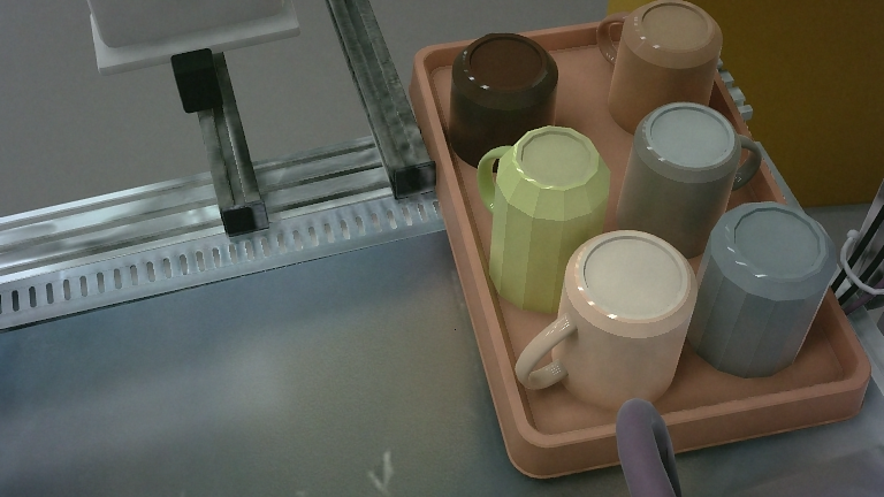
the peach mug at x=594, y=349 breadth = 0.074 meters
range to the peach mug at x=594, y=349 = 0.637 meters
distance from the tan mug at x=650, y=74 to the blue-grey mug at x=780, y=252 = 0.186 meters
